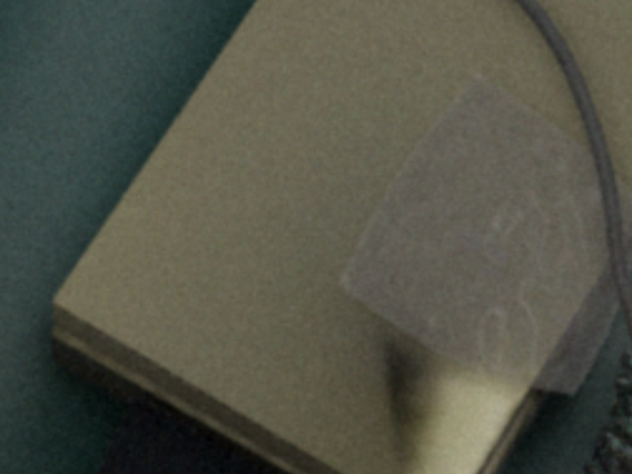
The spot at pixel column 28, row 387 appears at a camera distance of 1.84 m.
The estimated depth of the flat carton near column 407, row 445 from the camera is 1.77 m.
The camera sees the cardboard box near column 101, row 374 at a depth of 1.82 m.
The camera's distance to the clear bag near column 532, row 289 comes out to 1.79 m.
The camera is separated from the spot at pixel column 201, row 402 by 1.79 m.
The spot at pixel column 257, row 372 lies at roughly 1.78 m from the camera.
